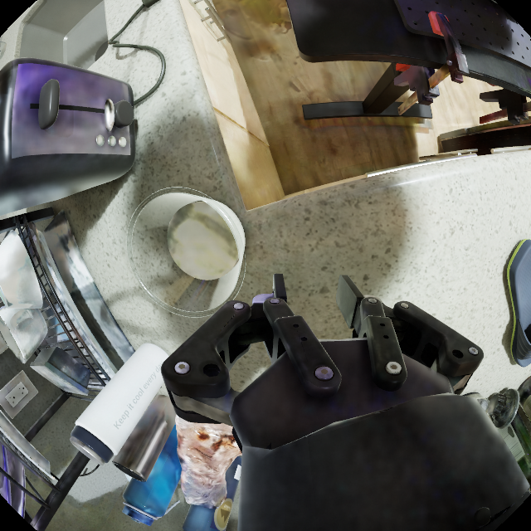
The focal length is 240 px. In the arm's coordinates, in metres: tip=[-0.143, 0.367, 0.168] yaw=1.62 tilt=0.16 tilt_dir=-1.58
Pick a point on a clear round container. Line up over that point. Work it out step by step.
Clear round container: pixel (197, 235)
Spot straight below the gripper: (309, 244)
Gap right in the image ≈ -0.128 m
Gap up in the image ≈ 0.007 m
Image right, in the arm's axes = (cos(yaw), sin(yaw)) = (cos(1.62), sin(1.62)) = (-0.049, 0.999)
Image up, in the arm's axes = (-sin(yaw), cos(yaw)) = (-0.999, -0.049)
Move = gap right × image right + gap up × image up = -0.128 × (-0.049, 0.999) + 0.007 × (-0.999, -0.049) = (-0.001, -0.128) m
New position = tip + move = (-0.143, 0.367) + (-0.001, -0.128) = (-0.144, 0.239) m
Length of the move = √((-0.001)² + (-0.128)²) = 0.128 m
Already lined up (within 0.02 m)? 0.128 ≥ 0.02, so no
